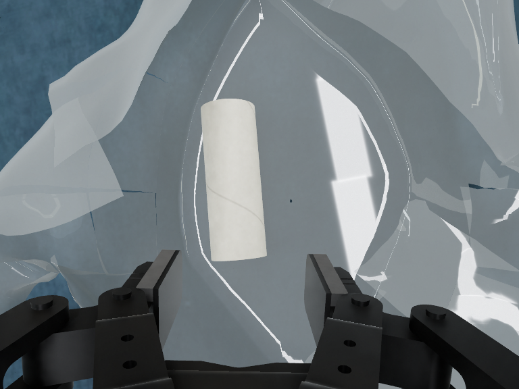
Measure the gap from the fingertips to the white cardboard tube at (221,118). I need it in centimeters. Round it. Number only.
15
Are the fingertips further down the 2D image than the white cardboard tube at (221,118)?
yes
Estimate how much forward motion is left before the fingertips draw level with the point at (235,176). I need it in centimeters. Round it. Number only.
12
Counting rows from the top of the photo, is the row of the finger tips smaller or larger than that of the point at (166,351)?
smaller
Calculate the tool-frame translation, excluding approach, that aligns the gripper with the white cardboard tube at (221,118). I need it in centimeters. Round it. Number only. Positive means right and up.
[-2, 6]
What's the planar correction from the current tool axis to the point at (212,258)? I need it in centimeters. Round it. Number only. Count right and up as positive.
[-2, -4]
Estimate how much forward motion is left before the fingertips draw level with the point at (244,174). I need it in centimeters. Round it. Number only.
13
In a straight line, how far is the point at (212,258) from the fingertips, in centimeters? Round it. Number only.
13
